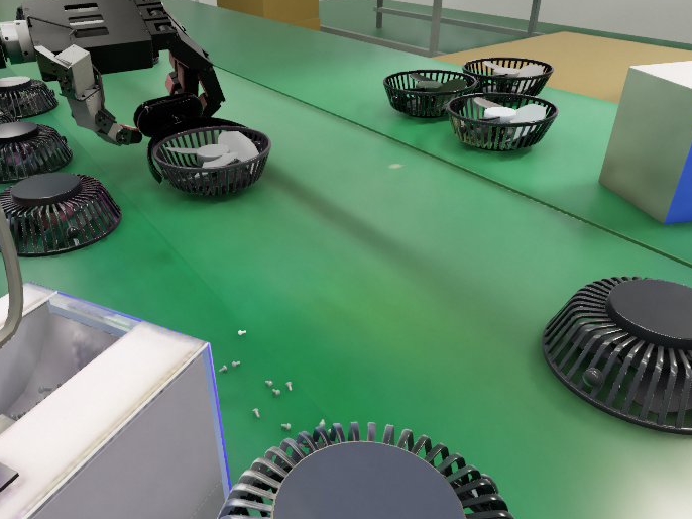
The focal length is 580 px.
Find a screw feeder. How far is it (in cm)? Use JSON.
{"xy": [71, 449], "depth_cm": 20.7}
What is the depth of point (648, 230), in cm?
60.1
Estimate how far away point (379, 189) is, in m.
0.72
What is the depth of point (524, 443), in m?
0.38
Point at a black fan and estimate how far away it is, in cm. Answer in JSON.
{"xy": [493, 133], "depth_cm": 81.3}
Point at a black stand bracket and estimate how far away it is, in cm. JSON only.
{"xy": [164, 118], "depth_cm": 76.5}
